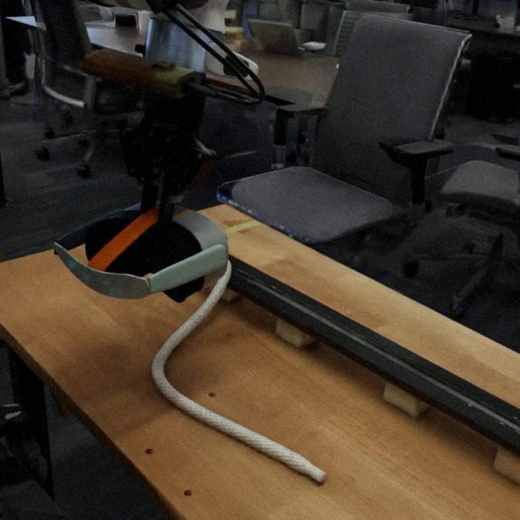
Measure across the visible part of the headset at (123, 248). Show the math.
Actual size ≈ 20.9 cm
Endpoints: (54, 243), (228, 256)
Size in pixels = sqrt((228 - 54)^2 + (256 - 243)^2) = 174 px
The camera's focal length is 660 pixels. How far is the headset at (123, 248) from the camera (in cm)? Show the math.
Distance from the camera = focal length * actual size / size in pixels = 660 * 20.9 / 174 = 79.3 cm
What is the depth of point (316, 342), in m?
1.020
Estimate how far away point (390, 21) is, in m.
2.308
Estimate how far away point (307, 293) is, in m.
1.165
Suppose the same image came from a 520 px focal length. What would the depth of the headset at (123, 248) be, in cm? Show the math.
Distance from the camera = focal length * actual size / size in pixels = 520 * 20.9 / 174 = 62.5 cm
